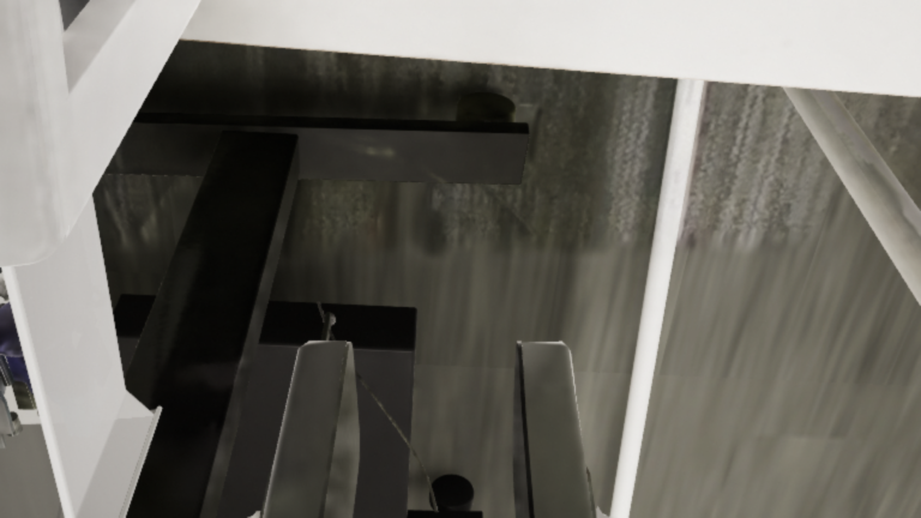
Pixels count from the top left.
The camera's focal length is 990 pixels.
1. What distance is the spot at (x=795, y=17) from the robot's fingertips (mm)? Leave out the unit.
234
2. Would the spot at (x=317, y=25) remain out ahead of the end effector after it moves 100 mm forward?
yes
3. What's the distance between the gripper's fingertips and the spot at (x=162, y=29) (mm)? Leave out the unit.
112
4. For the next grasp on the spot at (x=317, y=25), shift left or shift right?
left
